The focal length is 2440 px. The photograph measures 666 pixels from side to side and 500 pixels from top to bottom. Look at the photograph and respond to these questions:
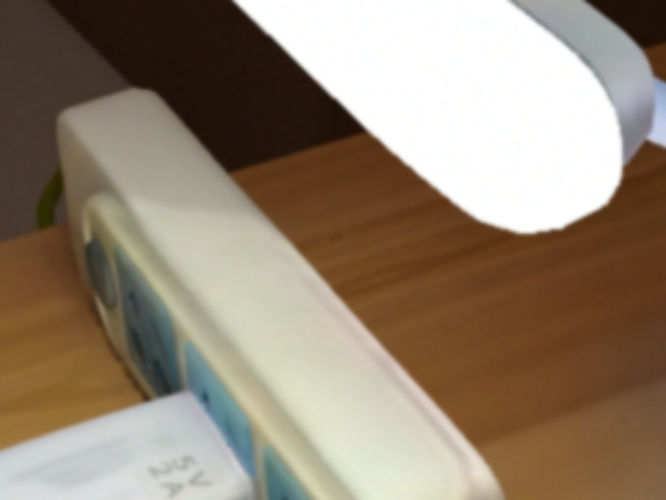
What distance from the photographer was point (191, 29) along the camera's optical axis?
205.3 centimetres

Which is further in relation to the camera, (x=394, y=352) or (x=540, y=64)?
(x=394, y=352)

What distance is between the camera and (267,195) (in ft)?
2.185

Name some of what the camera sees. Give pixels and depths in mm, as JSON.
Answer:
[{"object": "cream power strip", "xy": [374, 442], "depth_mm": 478}]

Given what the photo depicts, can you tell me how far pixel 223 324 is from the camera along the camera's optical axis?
517mm

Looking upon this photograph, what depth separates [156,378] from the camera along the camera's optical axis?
559 millimetres

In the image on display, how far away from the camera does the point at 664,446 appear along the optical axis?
1.874ft

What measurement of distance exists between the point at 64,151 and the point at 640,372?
0.496 ft

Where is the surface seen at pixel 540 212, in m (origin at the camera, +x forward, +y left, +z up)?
(0.256, -0.022, 0.004)

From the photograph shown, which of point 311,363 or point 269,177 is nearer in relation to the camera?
point 311,363

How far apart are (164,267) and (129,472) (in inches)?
2.06

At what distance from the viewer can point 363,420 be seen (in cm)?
48.4

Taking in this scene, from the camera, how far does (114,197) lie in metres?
0.567

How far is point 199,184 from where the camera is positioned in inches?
22.01

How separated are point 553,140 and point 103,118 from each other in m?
0.350

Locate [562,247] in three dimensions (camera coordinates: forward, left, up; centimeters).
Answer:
(64.2, -6.0, 0.1)

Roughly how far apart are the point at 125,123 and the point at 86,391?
0.217ft

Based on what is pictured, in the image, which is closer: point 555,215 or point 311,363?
point 555,215
